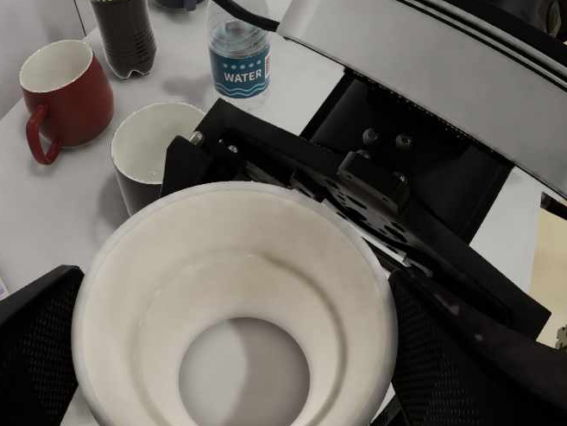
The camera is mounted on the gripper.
(1) Give the depth of the red cup @ (69, 119) relative to the camera. Answer in millimetres.
Solution: 389
(2) Guess how far the point at (328, 153) is from the lens. Answer in millimetres.
Solution: 140
(3) If I'm looking through this camera, how far away is the point at (216, 232) (millimetres)?
Solution: 123
(4) I need the actual distance from the point at (216, 232) to the point at (441, 105), not the on-screen one. Answer in millimetres.
Solution: 71
(5) What depth would a depth sensor at the camera report for the point at (441, 105) (millimetres)?
Solution: 75
(6) Judge whether the point at (322, 391) lies more than 60 millimetres away from the camera. (Y/N)
Solution: Y.
(7) Is the point at (261, 176) further away from the camera than the point at (166, 35)? (Y/N)
Solution: N.
(8) Need depth of the point at (298, 387) from the camera. Answer in millimetres.
Solution: 157
